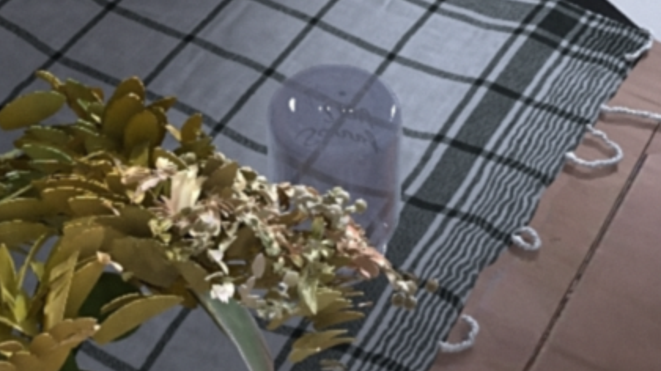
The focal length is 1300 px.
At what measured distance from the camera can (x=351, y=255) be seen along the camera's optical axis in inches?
18.41

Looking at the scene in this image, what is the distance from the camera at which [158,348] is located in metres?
0.718

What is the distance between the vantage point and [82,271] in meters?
0.425

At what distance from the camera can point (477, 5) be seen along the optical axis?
88.5 cm

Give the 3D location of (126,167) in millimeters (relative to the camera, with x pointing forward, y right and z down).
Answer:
(479, -72, -7)

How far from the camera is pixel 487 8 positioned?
0.884m

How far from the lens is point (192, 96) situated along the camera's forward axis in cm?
83.5

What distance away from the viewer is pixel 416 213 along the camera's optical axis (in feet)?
2.528

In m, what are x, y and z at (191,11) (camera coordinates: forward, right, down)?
(0.885, -0.093, -0.117)

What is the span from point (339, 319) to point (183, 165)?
0.079 meters

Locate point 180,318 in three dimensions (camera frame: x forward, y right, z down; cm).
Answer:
(72.8, -8.1, 7.2)

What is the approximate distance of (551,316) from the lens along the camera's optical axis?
2.402 feet

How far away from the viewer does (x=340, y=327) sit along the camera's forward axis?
0.722 metres
